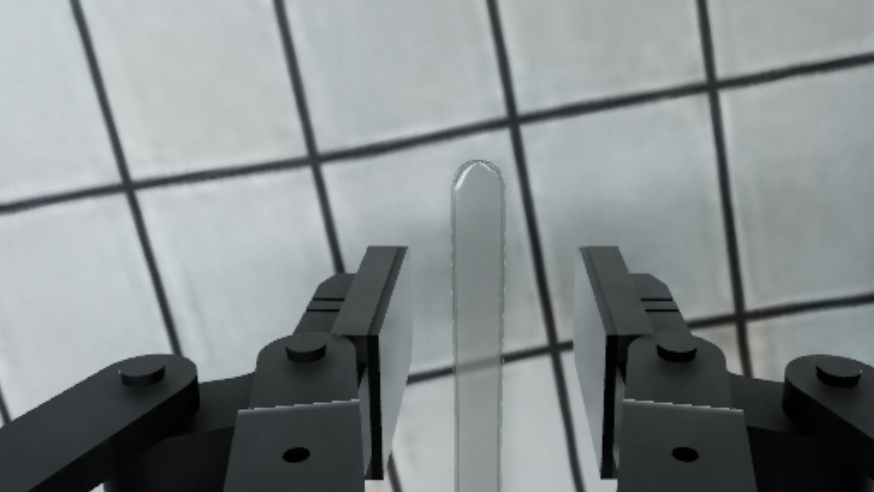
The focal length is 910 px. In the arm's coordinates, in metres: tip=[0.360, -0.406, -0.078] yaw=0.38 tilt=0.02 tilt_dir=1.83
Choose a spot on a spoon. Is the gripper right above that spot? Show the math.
Spoon: pixel (486, 356)
Spot straight below the gripper: (492, 268)
Offset right in the picture ≈ -0.001 m
Offset up in the picture ≈ -0.018 m
Picture right, in the arm's axes = (cos(yaw), sin(yaw)) = (cos(0.38), sin(0.38)) = (0.929, 0.371)
Picture up, in the arm's axes = (-sin(yaw), cos(yaw)) = (-0.371, 0.929)
Move = offset right × picture right + offset up × picture up = -0.001 × (0.929, 0.371) + (-0.018) × (-0.371, 0.929) = (0.006, -0.017) m
Target = tip + move = (0.360, -0.406) + (0.006, -0.017) = (0.366, -0.423) m
Length of the move = √(0.006² + (-0.017)²) = 0.018 m
Lined up (within 0.02 m)? 0.018 < 0.02, so yes
